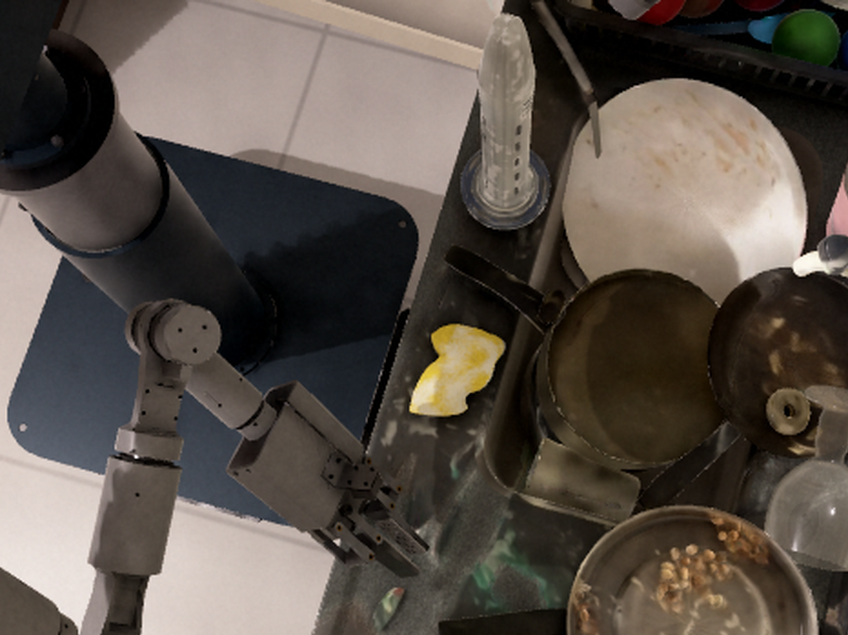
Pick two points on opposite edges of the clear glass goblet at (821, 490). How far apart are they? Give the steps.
Actual size ≈ 17.7 cm
Edges: (804, 563), (847, 389)
Size in pixels = √((847 − 804)² + (563 − 389)²) = 179 px
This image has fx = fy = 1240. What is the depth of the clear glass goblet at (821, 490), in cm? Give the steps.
Distance = focal length × actual size ÷ size in pixels = 1240 × 17.7 ÷ 179 = 122.6 cm
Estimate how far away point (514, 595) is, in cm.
120.8
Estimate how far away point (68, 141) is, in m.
1.12
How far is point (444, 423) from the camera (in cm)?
124.7
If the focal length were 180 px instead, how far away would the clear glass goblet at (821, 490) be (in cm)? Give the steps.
Distance = focal length × actual size ÷ size in pixels = 180 × 17.7 ÷ 179 = 17.8 cm
